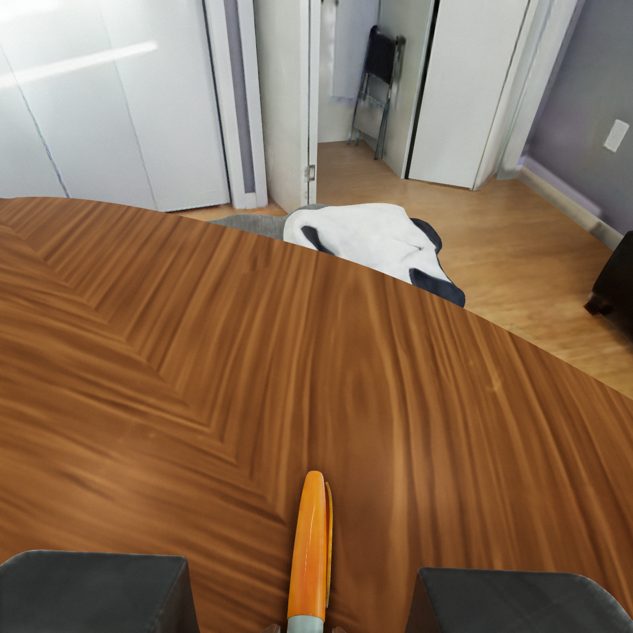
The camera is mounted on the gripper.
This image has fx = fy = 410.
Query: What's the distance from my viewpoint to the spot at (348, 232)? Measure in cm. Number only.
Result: 104.2
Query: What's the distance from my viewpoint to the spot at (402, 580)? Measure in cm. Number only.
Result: 15.1
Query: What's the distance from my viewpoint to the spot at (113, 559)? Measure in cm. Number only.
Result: 4.3
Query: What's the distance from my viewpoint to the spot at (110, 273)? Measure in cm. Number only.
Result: 26.9
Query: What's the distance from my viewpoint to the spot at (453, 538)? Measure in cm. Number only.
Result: 16.2
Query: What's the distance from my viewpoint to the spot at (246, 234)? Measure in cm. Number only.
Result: 30.8
